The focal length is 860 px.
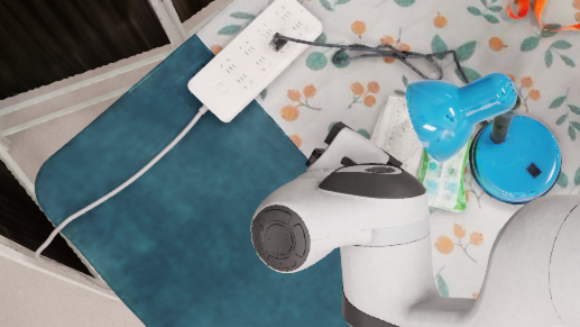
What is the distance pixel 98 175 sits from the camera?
4.647 feet

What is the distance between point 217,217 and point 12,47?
70.5 centimetres

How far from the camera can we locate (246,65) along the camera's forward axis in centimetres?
141.1

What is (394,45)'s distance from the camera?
56.37 inches

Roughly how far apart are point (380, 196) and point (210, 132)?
0.61 metres

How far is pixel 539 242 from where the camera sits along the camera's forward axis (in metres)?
0.67

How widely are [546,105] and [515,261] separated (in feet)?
2.48

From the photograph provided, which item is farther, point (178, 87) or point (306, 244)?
point (178, 87)

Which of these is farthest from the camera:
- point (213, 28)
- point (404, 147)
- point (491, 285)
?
point (213, 28)

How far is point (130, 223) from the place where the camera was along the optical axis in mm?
1391

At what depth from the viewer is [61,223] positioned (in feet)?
4.60

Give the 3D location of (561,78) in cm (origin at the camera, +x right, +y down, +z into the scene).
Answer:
(44.7, -14.1, 139.3)

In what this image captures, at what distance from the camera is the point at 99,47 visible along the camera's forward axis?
1940 mm

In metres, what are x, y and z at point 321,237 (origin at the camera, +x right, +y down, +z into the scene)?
(0.031, 0.073, 0.849)

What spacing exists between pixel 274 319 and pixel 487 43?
57.1 centimetres

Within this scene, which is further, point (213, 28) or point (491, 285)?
point (213, 28)

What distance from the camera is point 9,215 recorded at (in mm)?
1648

